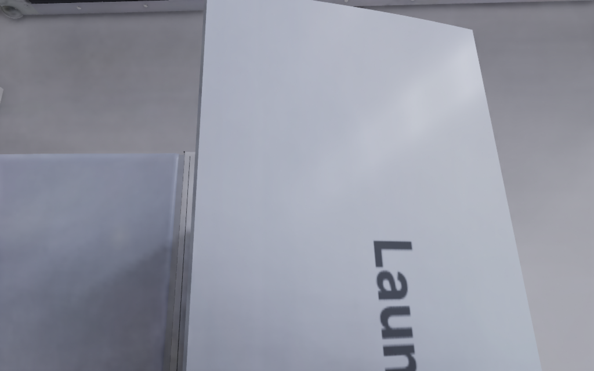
**Along the viewing direction, how far away is pixel (298, 163)? A rough figure will do.**
10 cm

**Along the viewing direction, how far away is pixel (359, 44)? A rough figure will do.**
11 cm

**Along the viewing direction, how far away is pixel (478, 235)? A rough figure will do.**
10 cm

**Along the viewing direction, how far away is pixel (466, 40)? A rough figure will do.**
13 cm

**Along the viewing direction, how far away is pixel (5, 335)? A rough figure will do.**
18 cm

**Along the viewing direction, how far away is pixel (336, 9)? A rough figure will do.**
11 cm

**Let me know whether pixel (73, 223) is farther from the camera than 30 cm. Yes or no?**
No

**How far apart are pixel (298, 163) and pixel (73, 223) in real space, point to point? A rough figure will do.**
16 cm

